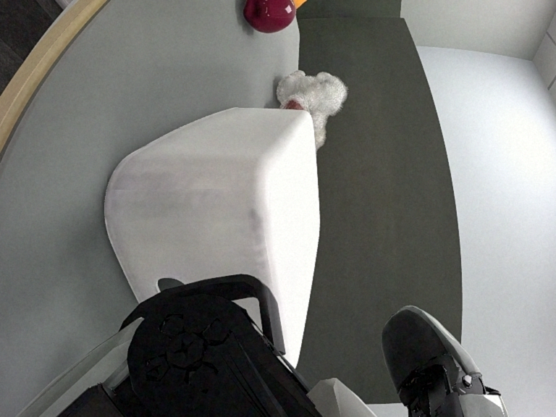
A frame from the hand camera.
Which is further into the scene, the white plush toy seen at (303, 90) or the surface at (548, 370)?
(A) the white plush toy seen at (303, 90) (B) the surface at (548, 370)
(B)
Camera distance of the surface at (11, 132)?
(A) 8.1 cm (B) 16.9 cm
(A)
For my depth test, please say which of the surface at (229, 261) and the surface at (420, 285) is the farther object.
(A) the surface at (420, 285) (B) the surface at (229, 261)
(A)
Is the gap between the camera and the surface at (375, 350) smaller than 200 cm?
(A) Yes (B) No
(A)
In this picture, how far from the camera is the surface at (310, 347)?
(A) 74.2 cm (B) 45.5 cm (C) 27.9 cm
(A)
